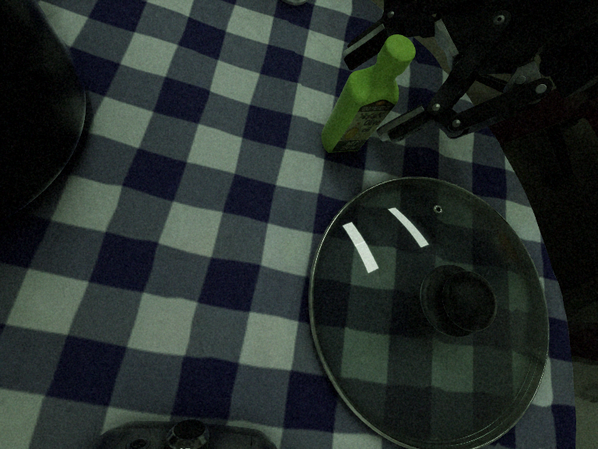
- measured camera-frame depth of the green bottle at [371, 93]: 7.9 inches
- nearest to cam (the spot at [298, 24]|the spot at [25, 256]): the spot at [25, 256]
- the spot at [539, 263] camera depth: 11.7 inches
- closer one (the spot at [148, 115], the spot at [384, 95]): the spot at [384, 95]
